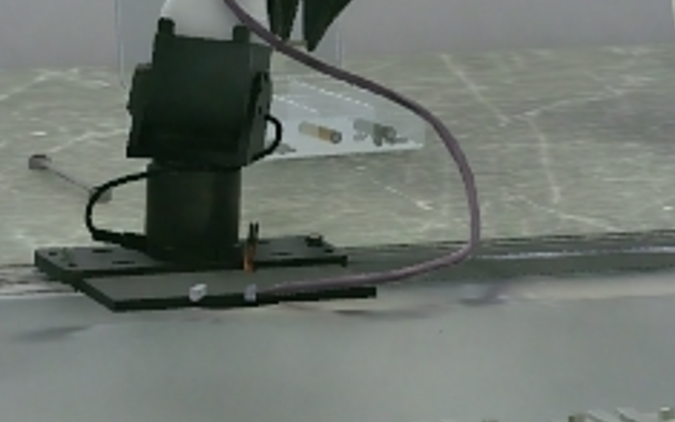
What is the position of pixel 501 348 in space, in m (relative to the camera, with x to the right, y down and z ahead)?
(0.102, 0.086, 2.930)

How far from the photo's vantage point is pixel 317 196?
3372mm

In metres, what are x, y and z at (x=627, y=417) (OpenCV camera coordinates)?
(0.166, 0.118, 2.683)

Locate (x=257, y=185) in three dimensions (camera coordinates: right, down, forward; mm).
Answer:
(-58, -19, 3406)

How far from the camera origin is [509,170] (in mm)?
3491

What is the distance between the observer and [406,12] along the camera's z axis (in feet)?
13.05

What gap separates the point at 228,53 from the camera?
306.4 cm

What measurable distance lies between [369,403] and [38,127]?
0.86 metres

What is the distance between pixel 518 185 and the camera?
3439mm

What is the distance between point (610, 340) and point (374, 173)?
1.743 ft

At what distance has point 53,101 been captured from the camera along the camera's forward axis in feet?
12.15

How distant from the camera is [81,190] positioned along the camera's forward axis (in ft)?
11.04

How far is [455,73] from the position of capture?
389.5cm

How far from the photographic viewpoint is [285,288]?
9.849 feet
